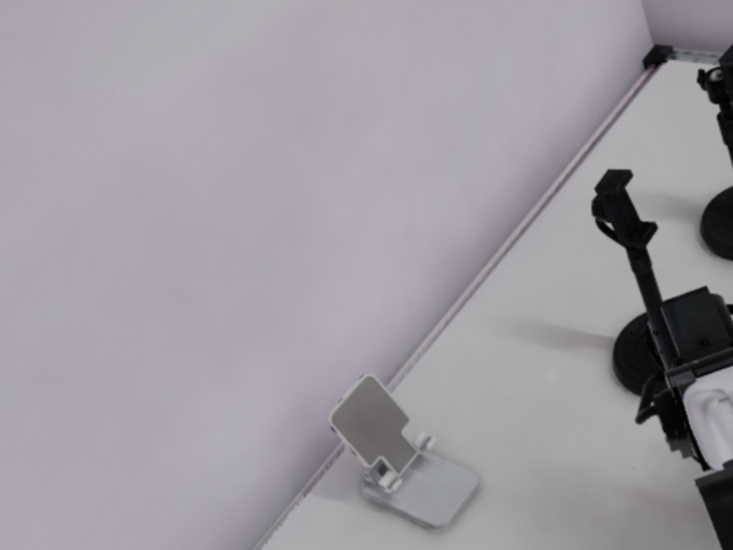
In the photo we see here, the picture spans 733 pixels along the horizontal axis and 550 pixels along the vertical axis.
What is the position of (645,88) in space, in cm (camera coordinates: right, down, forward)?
(34.8, -23.2, 152.8)

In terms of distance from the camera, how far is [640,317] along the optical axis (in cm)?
122.5

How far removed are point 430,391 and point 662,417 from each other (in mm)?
534

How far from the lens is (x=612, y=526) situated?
1.078 m

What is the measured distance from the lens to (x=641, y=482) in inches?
43.31

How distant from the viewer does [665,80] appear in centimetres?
152.4

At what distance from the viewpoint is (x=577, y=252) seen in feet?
4.446

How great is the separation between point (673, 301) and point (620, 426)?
1.096ft

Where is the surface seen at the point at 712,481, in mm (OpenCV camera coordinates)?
(157, 94, 555)

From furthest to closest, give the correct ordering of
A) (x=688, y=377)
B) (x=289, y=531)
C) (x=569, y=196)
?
(x=569, y=196)
(x=289, y=531)
(x=688, y=377)

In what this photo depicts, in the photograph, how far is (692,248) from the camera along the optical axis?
129.1 centimetres

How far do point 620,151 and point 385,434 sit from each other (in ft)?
1.656

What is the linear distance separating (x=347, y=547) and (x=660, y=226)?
485 mm

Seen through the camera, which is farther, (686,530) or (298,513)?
(298,513)

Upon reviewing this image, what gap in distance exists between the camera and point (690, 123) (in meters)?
1.444

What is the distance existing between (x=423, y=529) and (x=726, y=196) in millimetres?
482

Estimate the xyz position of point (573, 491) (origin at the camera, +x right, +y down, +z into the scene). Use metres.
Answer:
(0.189, 0.198, 1.122)

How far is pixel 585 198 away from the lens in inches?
55.82

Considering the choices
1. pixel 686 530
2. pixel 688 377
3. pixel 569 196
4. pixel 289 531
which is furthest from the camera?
pixel 569 196

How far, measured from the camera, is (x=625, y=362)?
1189 millimetres

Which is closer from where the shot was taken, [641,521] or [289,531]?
[641,521]

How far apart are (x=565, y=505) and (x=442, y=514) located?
0.116 m

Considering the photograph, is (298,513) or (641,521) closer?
(641,521)
